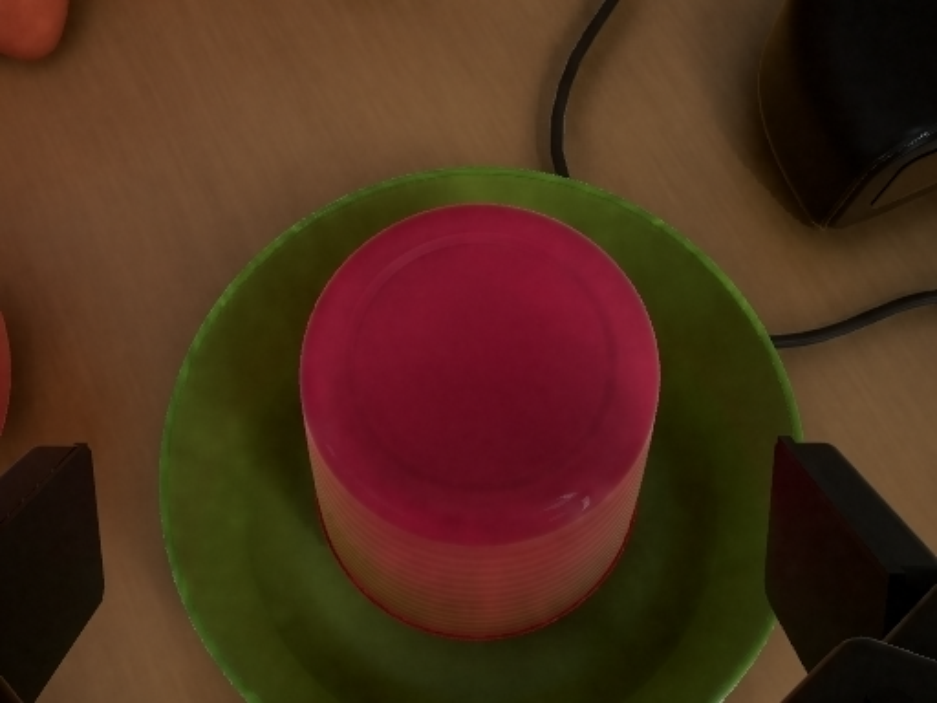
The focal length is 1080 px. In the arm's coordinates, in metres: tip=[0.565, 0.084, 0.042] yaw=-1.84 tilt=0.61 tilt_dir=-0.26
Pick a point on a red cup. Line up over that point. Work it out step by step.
Red cup: pixel (504, 368)
Spot straight below the gripper: (438, 495)
Gap right in the picture ≈ 0.010 m
Gap up in the picture ≈ 0.019 m
Picture right, in the arm's axes = (cos(yaw), sin(yaw)) = (cos(-1.84), sin(-1.84)) = (-0.266, -0.964)
Picture up, in the arm's axes = (-sin(yaw), cos(yaw)) = (0.964, -0.266)
Move = gap right × picture right + gap up × picture up = 0.010 × (-0.266, -0.964) + 0.019 × (0.964, -0.266) = (0.016, -0.015) m
Target = tip + move = (0.565, 0.084) + (0.016, -0.015) = (0.581, 0.069) m
Distance to move = √(0.016² + (-0.015)²) = 0.022 m
Already lined up (within 0.02 m)? 0.022 ≥ 0.02, so no
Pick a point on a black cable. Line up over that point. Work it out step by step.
Black cable: pixel (570, 72)
Spot straight below the gripper: (438, 495)
Gap right in the picture ≈ 0.030 m
Gap up in the picture ≈ 0.122 m
Picture right, in the arm's axes = (cos(yaw), sin(yaw)) = (cos(-1.84), sin(-1.84)) = (-0.266, -0.964)
Picture up, in the arm's axes = (-sin(yaw), cos(yaw)) = (0.964, -0.266)
Move = gap right × picture right + gap up × picture up = 0.030 × (-0.266, -0.964) + 0.122 × (0.964, -0.266) = (0.110, -0.061) m
Target = tip + move = (0.565, 0.084) + (0.110, -0.061) = (0.675, 0.023) m
Distance to move = √(0.110² + (-0.061)²) = 0.126 m
Already lined up (within 0.02 m)? 0.126 ≥ 0.02, so no
